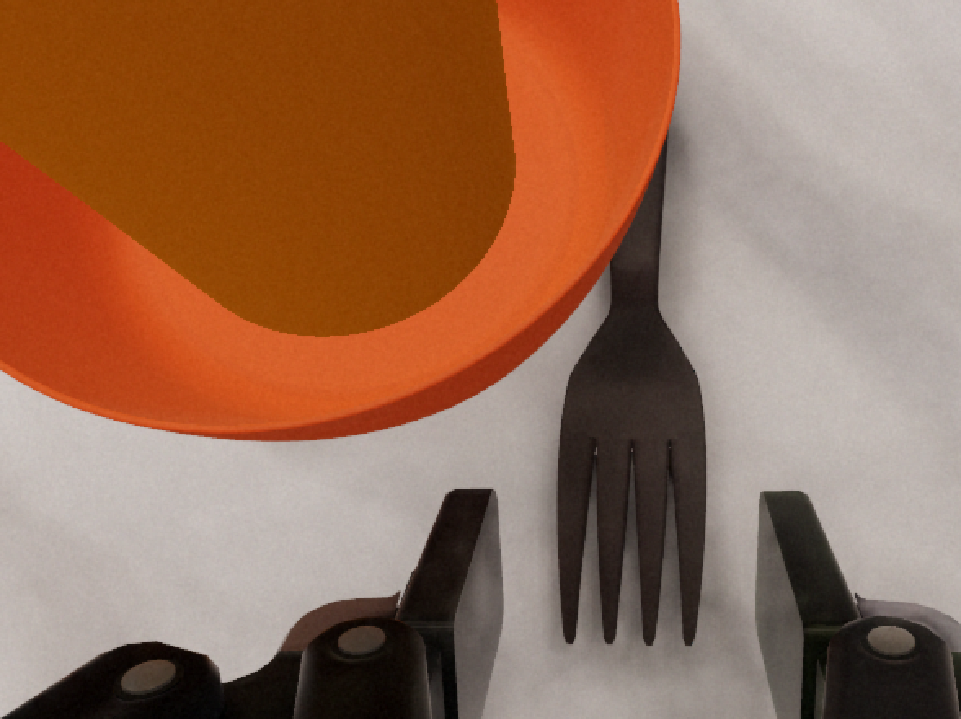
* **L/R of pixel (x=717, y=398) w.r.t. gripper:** right
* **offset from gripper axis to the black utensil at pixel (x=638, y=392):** right 0.2 centimeters, then up 1.0 centimeters
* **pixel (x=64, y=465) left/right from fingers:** left 9.8 centimeters
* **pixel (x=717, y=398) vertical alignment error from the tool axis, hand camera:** up 0.8 centimeters
